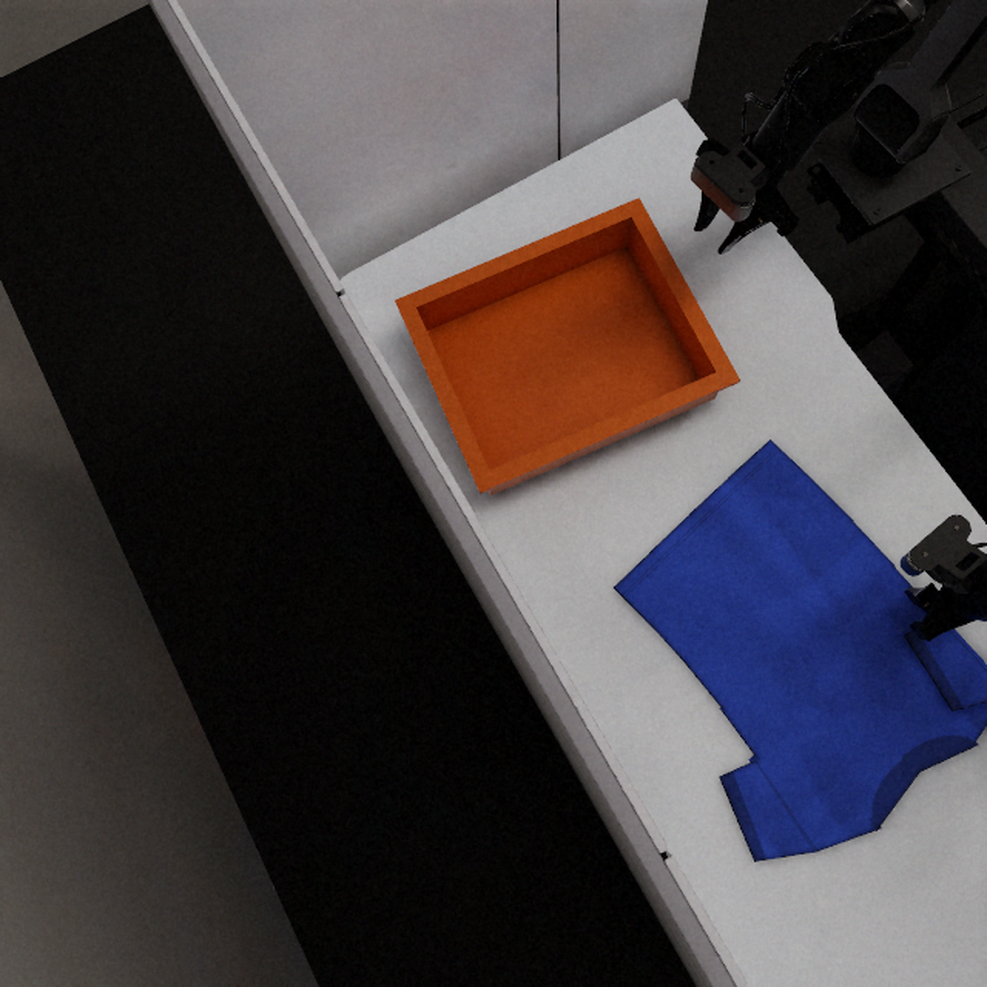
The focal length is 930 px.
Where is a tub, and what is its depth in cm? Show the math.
Position in the image: (611, 330)
Edges: (438, 400), (690, 290)
Size in pixels = √((690 - 438)² + (400 - 290)²) = 275 px
Real size ≈ 35.2 cm
Distance from the camera = focal length · real size / size in pixels = 930 · 35.2 / 275 = 119.0 cm
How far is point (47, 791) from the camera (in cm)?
120.6
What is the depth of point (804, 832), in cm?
107.7
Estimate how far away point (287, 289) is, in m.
2.145
